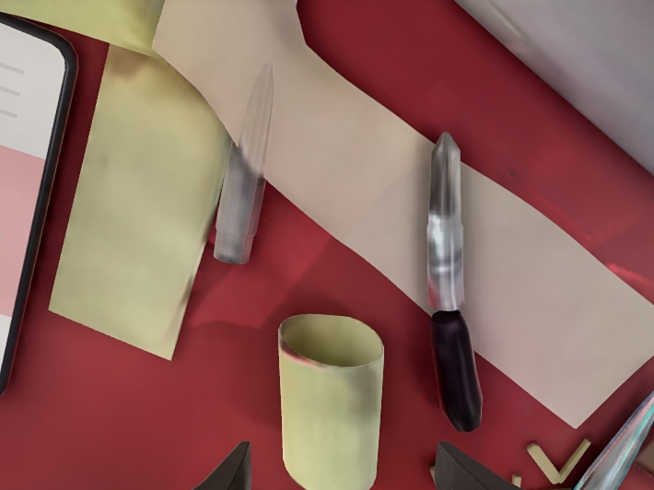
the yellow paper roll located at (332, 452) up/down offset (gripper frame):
down: 10 millimeters
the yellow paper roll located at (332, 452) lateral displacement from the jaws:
left: 2 millimeters
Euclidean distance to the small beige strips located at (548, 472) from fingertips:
109 millimeters
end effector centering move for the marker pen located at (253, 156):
left: 28 millimeters, up: 88 millimeters
